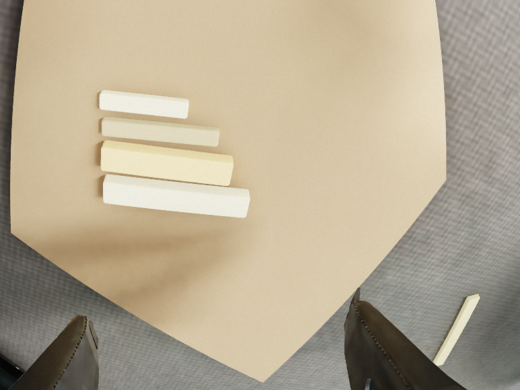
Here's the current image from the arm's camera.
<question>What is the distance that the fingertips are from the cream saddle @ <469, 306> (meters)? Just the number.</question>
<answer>0.176</answer>
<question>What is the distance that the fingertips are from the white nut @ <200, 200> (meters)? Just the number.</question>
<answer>0.041</answer>
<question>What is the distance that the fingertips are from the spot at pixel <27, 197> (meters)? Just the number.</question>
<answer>0.078</answer>
